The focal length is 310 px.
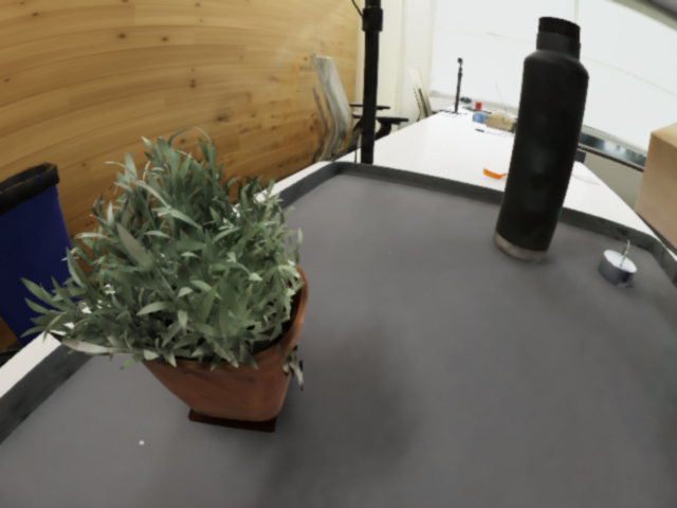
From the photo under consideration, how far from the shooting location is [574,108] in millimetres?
213

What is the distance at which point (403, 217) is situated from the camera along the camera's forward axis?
0.395 m

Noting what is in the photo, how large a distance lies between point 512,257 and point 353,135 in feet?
4.850

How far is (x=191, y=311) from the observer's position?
0.269 feet

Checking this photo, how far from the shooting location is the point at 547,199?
266mm

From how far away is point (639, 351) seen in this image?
0.184 m

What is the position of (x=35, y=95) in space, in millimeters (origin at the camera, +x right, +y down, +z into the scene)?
(-1384, -722, 810)

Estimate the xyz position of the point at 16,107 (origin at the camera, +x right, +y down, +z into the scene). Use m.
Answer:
(-1.433, -0.652, 0.741)

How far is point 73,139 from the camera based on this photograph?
1084mm

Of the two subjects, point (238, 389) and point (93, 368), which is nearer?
point (238, 389)

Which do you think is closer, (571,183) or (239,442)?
(239,442)

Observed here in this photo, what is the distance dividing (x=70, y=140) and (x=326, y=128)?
128.6 cm

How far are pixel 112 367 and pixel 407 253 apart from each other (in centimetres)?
28.9

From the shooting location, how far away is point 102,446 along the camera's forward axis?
12.4 centimetres

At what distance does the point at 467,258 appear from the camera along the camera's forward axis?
31.4cm

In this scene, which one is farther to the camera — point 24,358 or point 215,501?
point 24,358

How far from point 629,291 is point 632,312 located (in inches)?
1.94
